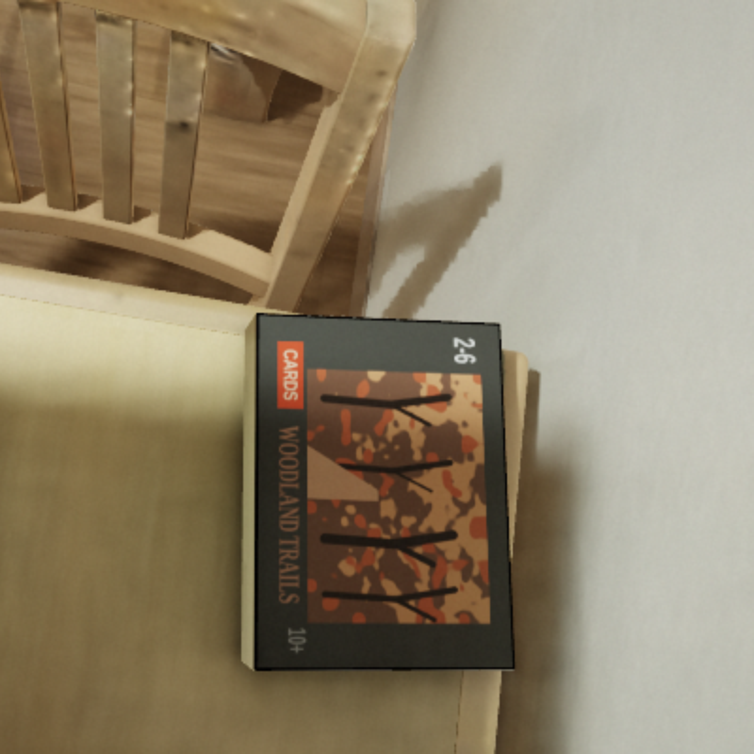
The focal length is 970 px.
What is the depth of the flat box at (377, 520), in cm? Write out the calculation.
Real size ≈ 19.3 cm
Opposite edges: (377, 319), (377, 670)
Size in the image = 670 - 319 = 351 px
Depth = focal length × real size / size in the image = 970 × 19.3 / 351 = 53.3 cm
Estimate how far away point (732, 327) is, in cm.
45.5
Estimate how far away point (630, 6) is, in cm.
63.6
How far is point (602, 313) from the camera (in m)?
0.59
